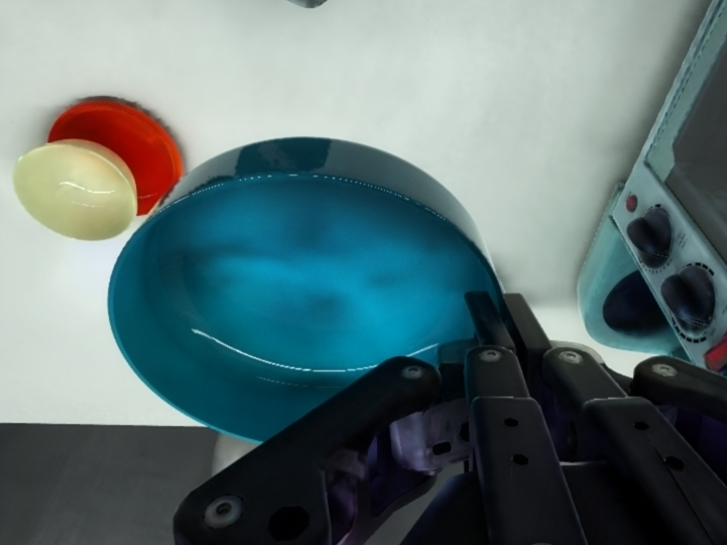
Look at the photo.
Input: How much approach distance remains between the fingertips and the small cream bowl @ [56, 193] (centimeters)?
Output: roughly 24.7 centimeters
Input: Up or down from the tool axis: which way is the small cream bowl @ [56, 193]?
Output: down
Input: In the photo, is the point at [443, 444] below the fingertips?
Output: yes
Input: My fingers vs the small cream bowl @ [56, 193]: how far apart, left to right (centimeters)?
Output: left by 27.7 centimeters
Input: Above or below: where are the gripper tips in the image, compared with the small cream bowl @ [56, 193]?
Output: below
